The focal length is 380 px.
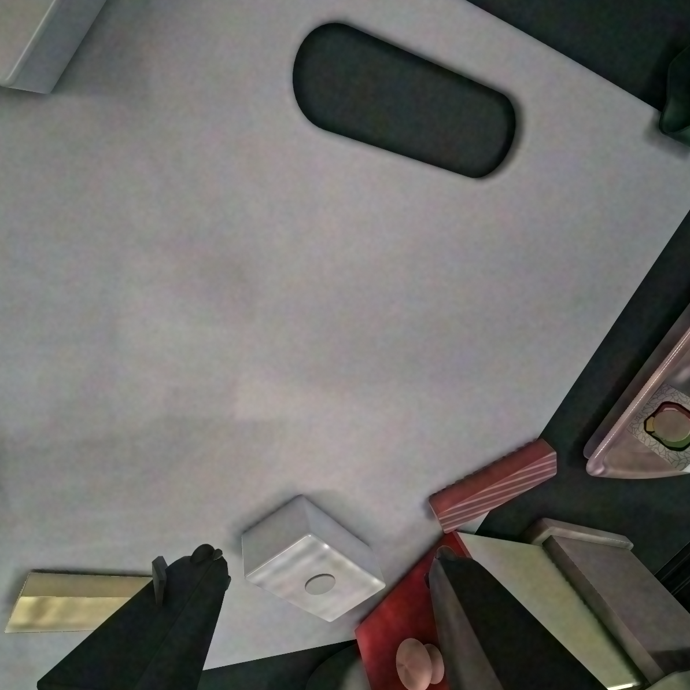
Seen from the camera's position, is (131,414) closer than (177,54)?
No

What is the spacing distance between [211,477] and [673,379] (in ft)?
0.907

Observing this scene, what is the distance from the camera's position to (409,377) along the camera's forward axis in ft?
0.555

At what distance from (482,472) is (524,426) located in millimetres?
35

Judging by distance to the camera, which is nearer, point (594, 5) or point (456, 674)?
point (456, 674)

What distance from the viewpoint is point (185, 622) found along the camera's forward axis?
0.064m

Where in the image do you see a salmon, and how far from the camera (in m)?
[528,467], 0.214 m

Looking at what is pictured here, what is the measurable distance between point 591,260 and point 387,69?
0.380 feet

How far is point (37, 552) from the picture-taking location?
6.15 inches

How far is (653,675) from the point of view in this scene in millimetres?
219

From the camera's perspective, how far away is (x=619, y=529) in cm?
35.2

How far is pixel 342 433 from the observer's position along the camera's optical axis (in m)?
0.174

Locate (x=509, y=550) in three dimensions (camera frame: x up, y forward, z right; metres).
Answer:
(-0.140, 0.259, 0.111)

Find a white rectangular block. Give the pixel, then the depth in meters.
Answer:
(329, 574), 0.187 meters

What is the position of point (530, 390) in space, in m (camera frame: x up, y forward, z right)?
(-0.024, 0.199, 0.096)

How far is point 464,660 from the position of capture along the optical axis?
61 mm

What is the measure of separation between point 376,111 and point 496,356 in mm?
115

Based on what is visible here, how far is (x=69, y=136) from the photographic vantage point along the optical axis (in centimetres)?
9.4

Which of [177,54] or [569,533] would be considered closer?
[177,54]
